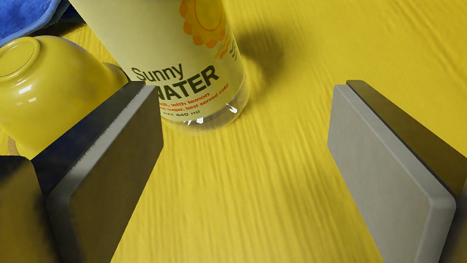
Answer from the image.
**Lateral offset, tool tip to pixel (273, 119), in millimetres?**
18 mm right

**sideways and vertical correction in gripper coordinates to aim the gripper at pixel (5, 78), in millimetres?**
131 mm left, then 18 mm down

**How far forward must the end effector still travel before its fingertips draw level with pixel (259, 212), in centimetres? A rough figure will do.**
6 cm

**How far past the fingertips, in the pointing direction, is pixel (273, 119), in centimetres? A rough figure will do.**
10 cm

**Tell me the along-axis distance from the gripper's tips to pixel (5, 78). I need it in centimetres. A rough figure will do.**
9 cm

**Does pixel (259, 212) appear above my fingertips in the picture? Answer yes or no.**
No

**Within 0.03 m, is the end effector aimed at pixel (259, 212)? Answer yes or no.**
No

